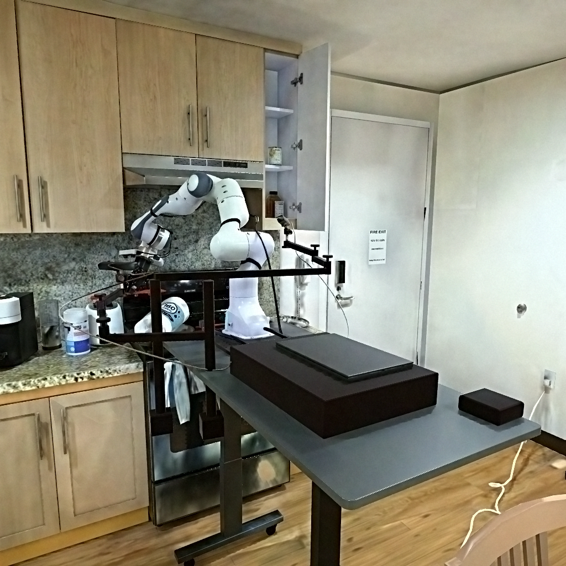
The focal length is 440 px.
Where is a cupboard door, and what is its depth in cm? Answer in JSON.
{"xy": [94, 423], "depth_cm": 198.9}
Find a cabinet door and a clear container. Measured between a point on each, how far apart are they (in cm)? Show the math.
Cabinet door: pixel (222, 100), depth ~ 234.5 cm
Clear container: pixel (54, 333), depth ~ 219.4 cm
Difference in the image plane ~ 145.8 cm
Depth difference = 234.5 - 219.4 = 15.1 cm
Distance = sqrt(difference in the image plane**2 + depth difference**2) = sqrt(145.8**2 + 15.1**2) = 146.6 cm
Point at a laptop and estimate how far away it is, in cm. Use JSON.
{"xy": [323, 352], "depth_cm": 125.3}
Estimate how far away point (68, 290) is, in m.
2.380
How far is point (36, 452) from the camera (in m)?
1.891
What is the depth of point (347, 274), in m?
3.275
